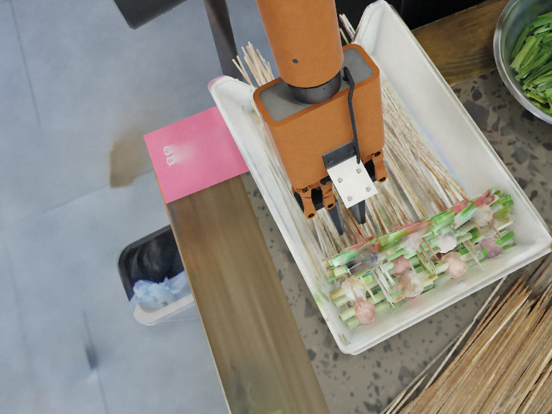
is the white tray near (240, 93) more distant from the lens than the skewered food near (354, 265)
(A) No (B) Yes
B
is the point at (345, 100) more distant from the lens than the point at (499, 190)
(A) Yes (B) No
B
is the point at (224, 41) more distant from the lens than the point at (287, 53)
(A) No (B) Yes
B
is the point at (289, 65) more distant from the lens than the point at (149, 19)
(A) Yes (B) No
A
dist the skewered food near (354, 265) to the white tray near (240, 93)?
(A) 479 mm (B) 270 mm
B
What distance is the point at (498, 42) from the camera at?
(A) 307 mm (B) 160 mm (C) 589 mm (D) 84 mm
C
